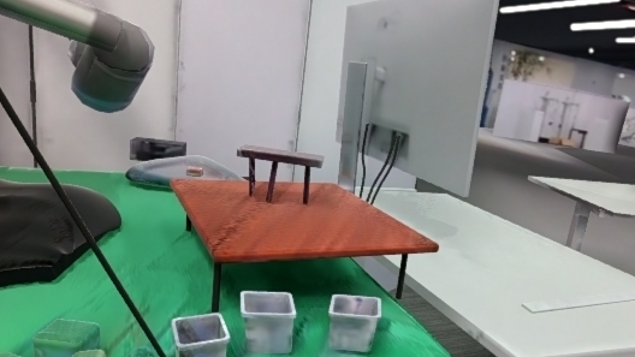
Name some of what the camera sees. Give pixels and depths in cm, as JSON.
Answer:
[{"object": "small tub", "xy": [355, 321], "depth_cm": 47.4}]

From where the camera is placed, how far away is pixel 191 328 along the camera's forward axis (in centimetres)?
44.8

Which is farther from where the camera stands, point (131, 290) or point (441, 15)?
point (441, 15)

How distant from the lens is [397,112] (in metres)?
1.026

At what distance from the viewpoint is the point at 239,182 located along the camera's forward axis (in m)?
0.817

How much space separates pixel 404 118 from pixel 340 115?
32.1 cm

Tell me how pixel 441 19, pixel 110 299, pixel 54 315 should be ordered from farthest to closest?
1. pixel 441 19
2. pixel 110 299
3. pixel 54 315

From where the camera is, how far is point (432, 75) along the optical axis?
2.989ft

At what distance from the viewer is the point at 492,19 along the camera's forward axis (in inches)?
30.12

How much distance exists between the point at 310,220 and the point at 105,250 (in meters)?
0.296

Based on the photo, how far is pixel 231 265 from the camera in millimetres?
687

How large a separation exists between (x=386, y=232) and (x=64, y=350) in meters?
0.385

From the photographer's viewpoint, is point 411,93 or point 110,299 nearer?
point 110,299

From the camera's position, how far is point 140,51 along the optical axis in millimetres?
996

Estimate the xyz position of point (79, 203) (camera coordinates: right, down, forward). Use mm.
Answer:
(-384, 42, 811)

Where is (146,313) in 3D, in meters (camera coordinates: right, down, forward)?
(-0.188, 0.150, 0.537)

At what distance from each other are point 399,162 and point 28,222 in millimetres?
668

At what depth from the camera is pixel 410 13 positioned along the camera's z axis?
0.986 metres
